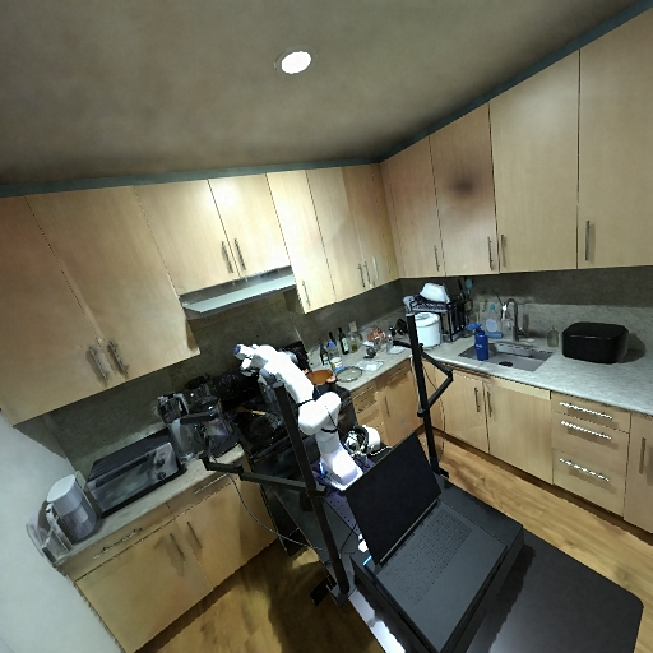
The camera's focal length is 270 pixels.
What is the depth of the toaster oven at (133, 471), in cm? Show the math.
Actual span ≈ 30.2 cm
Opposite edges: (122, 448), (145, 494)
Span in pixels = √((145 - 122)² + (494 - 448)²) = 51 px
Depth = focal length · actual span / span in pixels = 270 · 30.2 / 51 = 159.9 cm
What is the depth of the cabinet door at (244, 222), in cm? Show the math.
Actual span ≈ 38.1 cm
Opposite edges: (223, 228), (276, 214)
Span in pixels = √((276 - 223)² + (228 - 214)²) = 55 px
Depth = focal length · actual span / span in pixels = 270 · 38.1 / 55 = 187.0 cm
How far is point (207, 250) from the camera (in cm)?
166.9
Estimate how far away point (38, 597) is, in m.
1.07
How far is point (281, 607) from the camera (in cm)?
156.5
